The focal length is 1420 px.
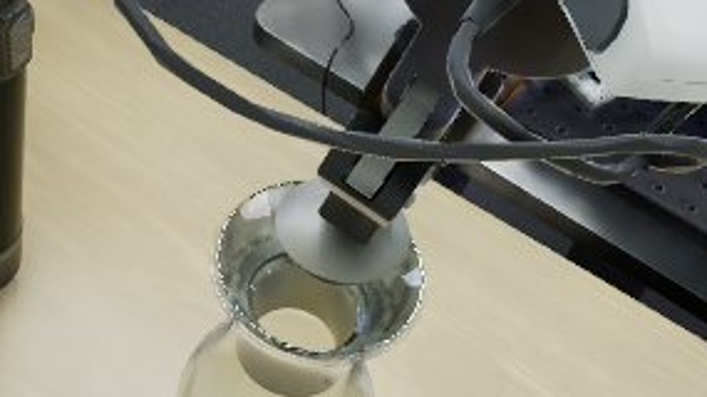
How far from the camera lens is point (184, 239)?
85.4 centimetres

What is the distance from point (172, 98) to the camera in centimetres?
92.4

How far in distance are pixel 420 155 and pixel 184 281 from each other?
0.547 meters

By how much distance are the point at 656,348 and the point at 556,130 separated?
17.7 centimetres

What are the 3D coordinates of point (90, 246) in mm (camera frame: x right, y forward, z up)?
(-156, 837, -29)

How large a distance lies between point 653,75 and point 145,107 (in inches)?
24.86

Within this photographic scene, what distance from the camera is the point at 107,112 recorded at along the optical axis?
0.905 m

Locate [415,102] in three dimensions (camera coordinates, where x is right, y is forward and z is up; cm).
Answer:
(1.8, 41.2, 2.8)

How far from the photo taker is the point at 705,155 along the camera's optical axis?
30.8 cm

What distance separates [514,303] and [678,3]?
57.1 centimetres

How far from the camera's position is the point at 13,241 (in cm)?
78.3

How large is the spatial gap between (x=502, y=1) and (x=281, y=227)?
0.199m

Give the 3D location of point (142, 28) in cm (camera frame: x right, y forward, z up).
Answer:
(-4.6, 30.9, 3.7)

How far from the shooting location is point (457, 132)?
1.454 ft

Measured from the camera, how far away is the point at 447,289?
34.34 inches

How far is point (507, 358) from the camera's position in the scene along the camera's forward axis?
84.9cm

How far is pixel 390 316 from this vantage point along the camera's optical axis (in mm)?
551
